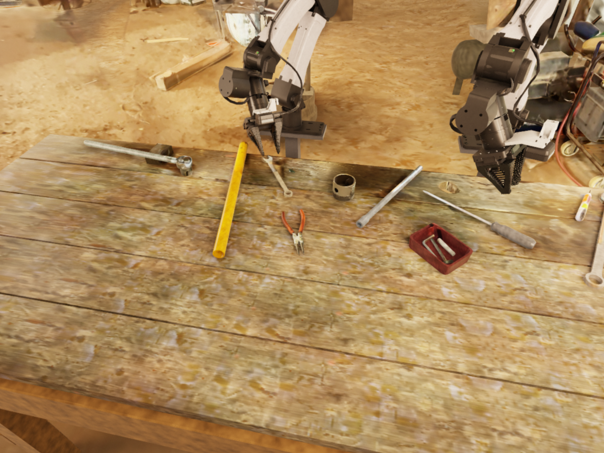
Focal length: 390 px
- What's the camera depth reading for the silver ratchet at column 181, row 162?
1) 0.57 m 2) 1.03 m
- 2) 1.03 m
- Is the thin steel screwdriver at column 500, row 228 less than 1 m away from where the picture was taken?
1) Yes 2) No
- 1) Yes
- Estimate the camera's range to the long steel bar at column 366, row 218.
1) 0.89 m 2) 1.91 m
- 1) 0.89 m
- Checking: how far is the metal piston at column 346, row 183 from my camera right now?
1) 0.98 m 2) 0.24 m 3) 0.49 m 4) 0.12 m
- 1) 0.98 m
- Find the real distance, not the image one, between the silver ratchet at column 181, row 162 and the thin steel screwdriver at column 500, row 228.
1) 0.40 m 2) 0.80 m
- 2) 0.80 m
